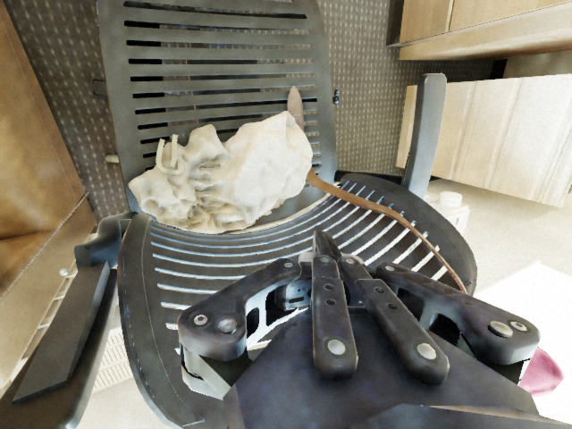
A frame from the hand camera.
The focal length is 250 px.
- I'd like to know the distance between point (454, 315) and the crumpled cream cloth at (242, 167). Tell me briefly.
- Looks like 42.5 cm.
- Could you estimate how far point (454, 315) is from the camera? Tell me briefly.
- It's roughly 9.9 cm from the lens.
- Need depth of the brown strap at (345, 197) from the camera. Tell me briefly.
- Looks like 49.1 cm.
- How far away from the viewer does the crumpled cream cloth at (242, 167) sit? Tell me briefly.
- The crumpled cream cloth at (242, 167) sits about 47.7 cm away.
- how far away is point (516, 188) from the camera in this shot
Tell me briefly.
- About 88.1 cm.
